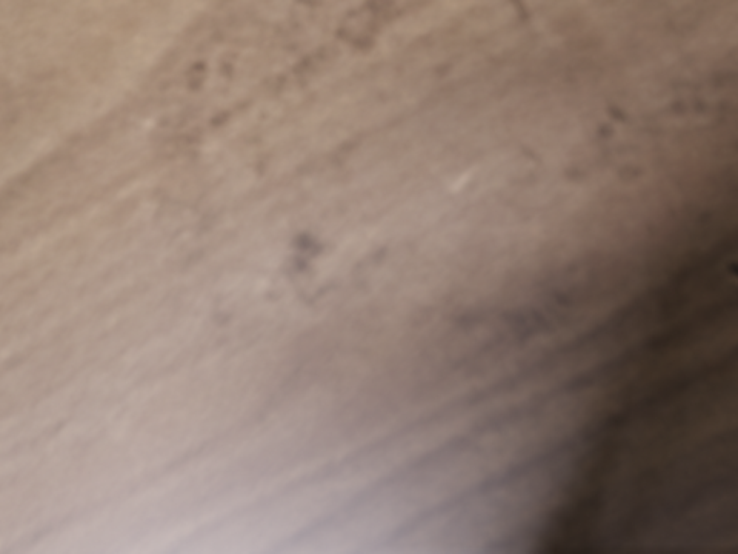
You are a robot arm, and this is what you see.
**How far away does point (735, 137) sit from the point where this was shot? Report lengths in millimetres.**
173

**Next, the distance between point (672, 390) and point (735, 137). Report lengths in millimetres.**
42

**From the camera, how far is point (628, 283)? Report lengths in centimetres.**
17.3

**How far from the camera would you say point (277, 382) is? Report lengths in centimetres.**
18.2

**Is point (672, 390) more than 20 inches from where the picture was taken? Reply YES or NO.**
NO

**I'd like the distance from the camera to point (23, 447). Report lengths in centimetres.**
18.8

